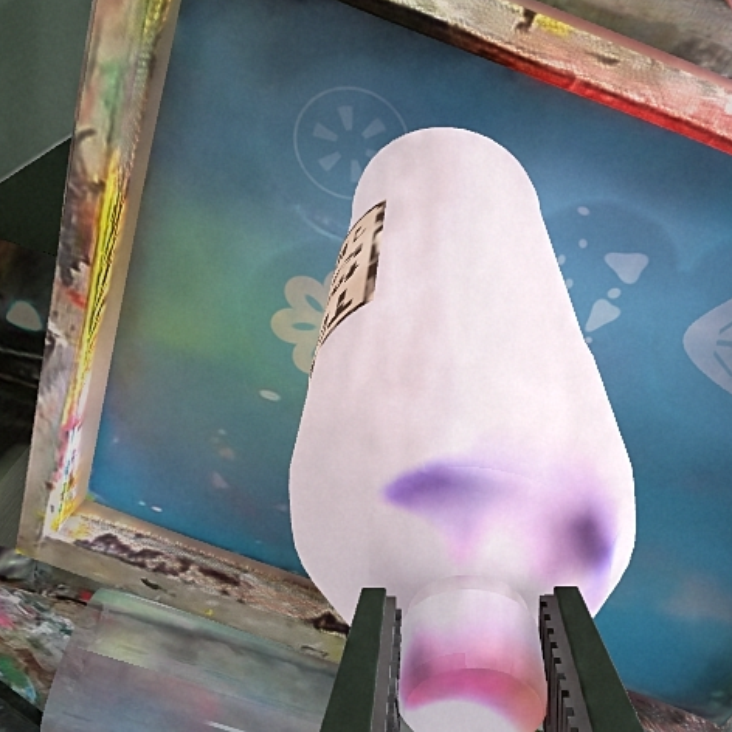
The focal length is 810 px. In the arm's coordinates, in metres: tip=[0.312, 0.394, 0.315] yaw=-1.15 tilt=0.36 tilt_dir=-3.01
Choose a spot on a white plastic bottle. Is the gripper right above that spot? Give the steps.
White plastic bottle: at (511, 493)
Spot straight below the gripper: (506, 185)
Error right in the image ≈ 0.006 m
Error up in the image ≈ 0.024 m (as if seen from straight overhead; perspective puts the point's pixel below the landing spot)
Image right, in the arm's axes = (cos(yaw), sin(yaw)) = (cos(-1.15), sin(-1.15)) = (0.408, -0.913)
Image up, in the arm's axes = (-sin(yaw), cos(yaw)) = (0.913, 0.408)
Move = error right × image right + error up × image up = 0.006 × (0.408, -0.913) + 0.024 × (0.913, 0.408) = (0.024, 0.004) m
New position = tip + move = (0.312, 0.394) + (0.024, 0.004) = (0.336, 0.398) m
Length of the move = √(0.024² + 0.004²) = 0.024 m
Lined up (within 0.02 m)? 0.024 ≥ 0.02, so no
